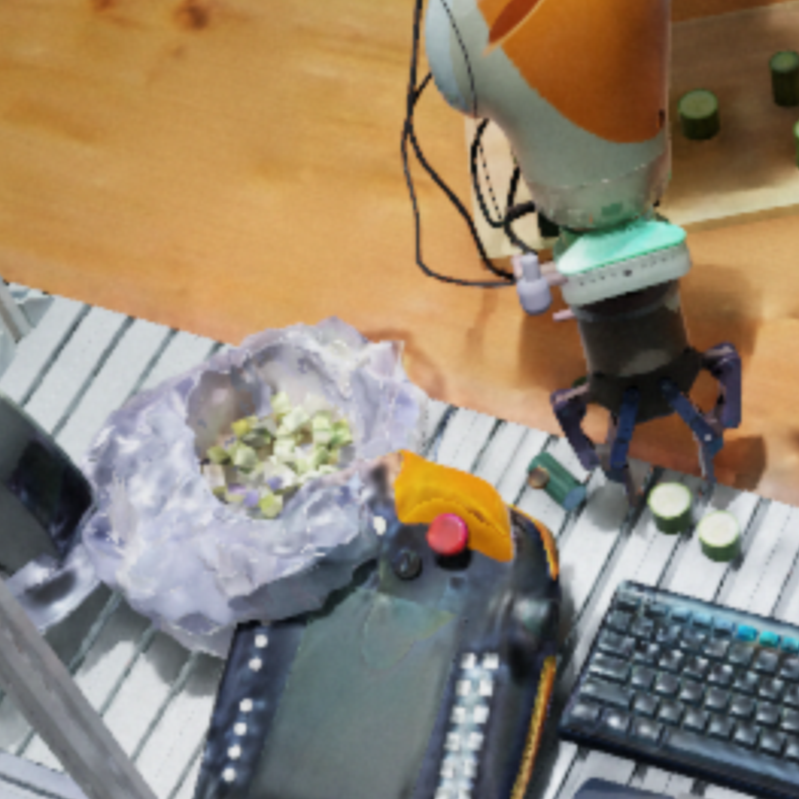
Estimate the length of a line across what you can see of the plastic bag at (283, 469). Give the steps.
Actual size ≈ 29.7 cm
Edges: (95, 570), (425, 395)
Size in pixels = √((425 − 95)² + (570 − 395)²) = 374 px
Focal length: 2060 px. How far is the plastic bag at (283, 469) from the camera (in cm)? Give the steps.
Depth = focal length × actual size ÷ size in pixels = 2060 × 29.7 ÷ 374 = 163.6 cm
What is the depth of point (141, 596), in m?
1.476
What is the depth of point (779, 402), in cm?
160.7
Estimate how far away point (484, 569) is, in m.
1.456
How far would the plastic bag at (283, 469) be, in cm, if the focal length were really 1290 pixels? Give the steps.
Depth = focal length × actual size ÷ size in pixels = 1290 × 29.7 ÷ 374 = 102.4 cm
